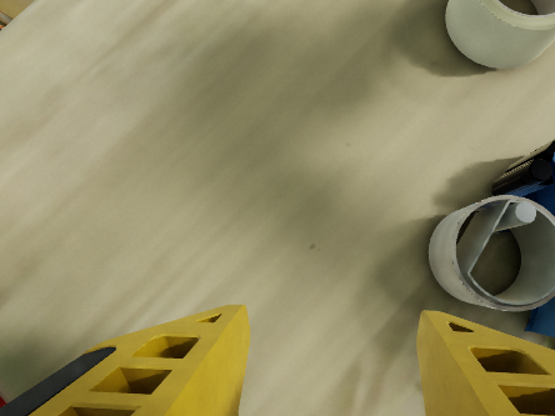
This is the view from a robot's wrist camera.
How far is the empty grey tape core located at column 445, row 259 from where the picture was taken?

The empty grey tape core located at column 445, row 259 appears at a camera distance of 0.228 metres.

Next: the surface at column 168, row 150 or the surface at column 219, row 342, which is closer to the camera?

Comparing the surface at column 168, row 150 with the surface at column 219, row 342, the nearer to the camera is the surface at column 219, row 342.

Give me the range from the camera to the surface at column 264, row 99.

Seen from the camera, the surface at column 264, row 99 lies at a depth of 0.313 metres.

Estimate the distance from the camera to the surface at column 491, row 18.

The depth of the surface at column 491, row 18 is 0.255 metres.

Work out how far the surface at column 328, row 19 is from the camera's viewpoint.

In camera coordinates, the surface at column 328, row 19 has a depth of 0.323 metres.

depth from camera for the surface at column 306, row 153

The estimated depth of the surface at column 306, row 153 from the camera is 0.297 metres.

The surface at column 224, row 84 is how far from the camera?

The surface at column 224, row 84 is at a depth of 0.320 metres.

